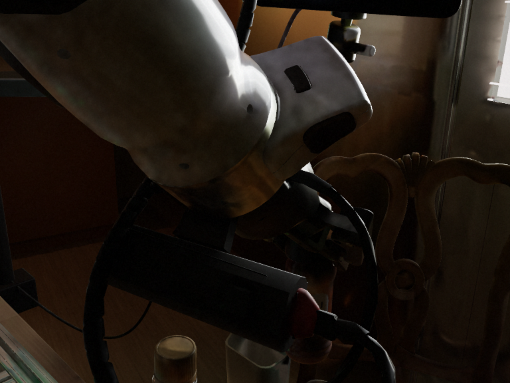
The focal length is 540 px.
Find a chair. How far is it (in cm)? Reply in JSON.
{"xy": [404, 274], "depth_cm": 115.7}
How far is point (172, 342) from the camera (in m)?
0.433
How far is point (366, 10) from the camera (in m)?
0.442
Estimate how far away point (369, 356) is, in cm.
117.9
